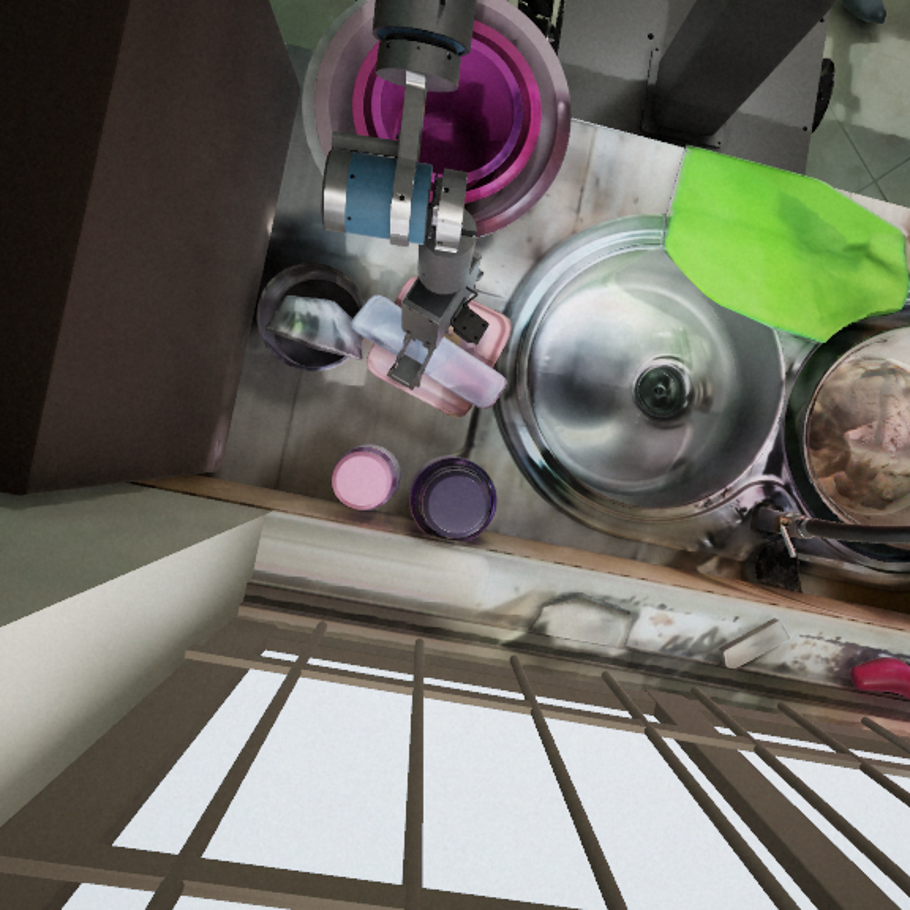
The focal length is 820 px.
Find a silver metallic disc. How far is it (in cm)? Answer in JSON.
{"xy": [609, 340], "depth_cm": 128.4}
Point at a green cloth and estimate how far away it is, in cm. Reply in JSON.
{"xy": [825, 270], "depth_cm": 115.7}
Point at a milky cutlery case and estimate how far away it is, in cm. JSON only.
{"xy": [454, 372], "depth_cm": 102.1}
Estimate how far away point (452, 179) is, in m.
0.61
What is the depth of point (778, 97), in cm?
171.3
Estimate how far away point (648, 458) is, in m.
1.29
